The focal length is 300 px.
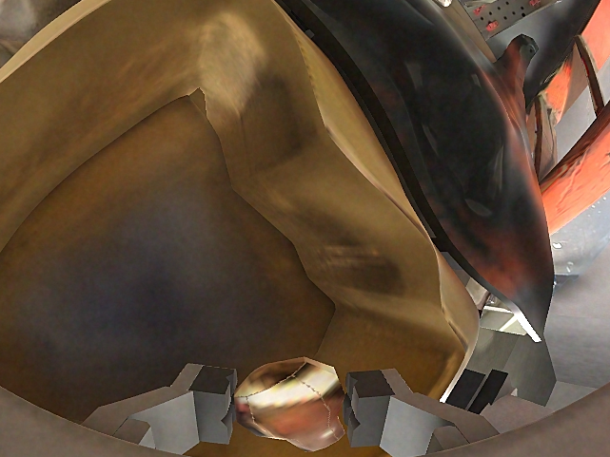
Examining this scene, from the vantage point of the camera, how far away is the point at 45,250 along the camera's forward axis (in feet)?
0.343

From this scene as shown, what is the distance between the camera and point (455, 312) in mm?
90

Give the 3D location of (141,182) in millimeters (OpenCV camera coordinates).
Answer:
(-80, -22, 130)

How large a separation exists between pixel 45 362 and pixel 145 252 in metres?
0.084

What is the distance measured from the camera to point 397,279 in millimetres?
104

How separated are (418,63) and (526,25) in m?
1.176

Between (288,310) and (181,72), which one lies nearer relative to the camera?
(181,72)

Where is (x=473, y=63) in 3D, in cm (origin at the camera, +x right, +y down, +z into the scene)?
(10.5, -10.0, 14.3)

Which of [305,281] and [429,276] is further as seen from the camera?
[305,281]

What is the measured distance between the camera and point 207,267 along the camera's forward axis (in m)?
0.145

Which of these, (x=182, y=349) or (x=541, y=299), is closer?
(x=182, y=349)

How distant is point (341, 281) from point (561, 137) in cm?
150.9

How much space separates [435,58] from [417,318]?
0.473 ft

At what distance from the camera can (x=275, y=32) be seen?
7.2 cm

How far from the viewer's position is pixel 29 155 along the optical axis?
0.068 m

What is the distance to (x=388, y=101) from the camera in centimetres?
9.3

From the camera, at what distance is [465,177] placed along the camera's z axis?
0.177 meters

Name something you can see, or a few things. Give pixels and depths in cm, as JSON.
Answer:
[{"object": "glossy curved panel", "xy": [379, 13], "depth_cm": 14.5}]
